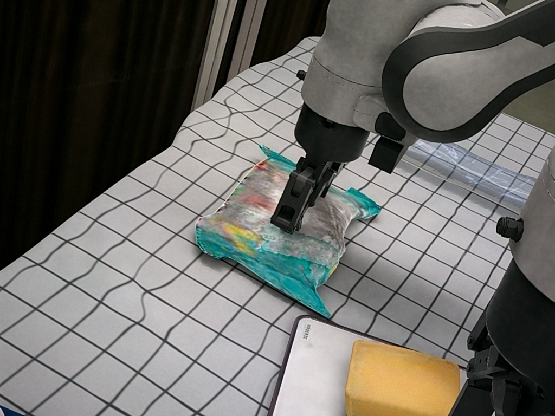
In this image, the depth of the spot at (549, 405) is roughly 16.6 in.
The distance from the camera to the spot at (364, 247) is 39.9 in.
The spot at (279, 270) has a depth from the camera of 35.8 in.
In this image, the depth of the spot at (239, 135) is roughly 45.0 in.
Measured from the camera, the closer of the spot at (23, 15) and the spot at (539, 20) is the spot at (539, 20).
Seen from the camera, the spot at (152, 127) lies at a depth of 55.5 in.
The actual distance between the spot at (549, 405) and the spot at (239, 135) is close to 30.1 in.
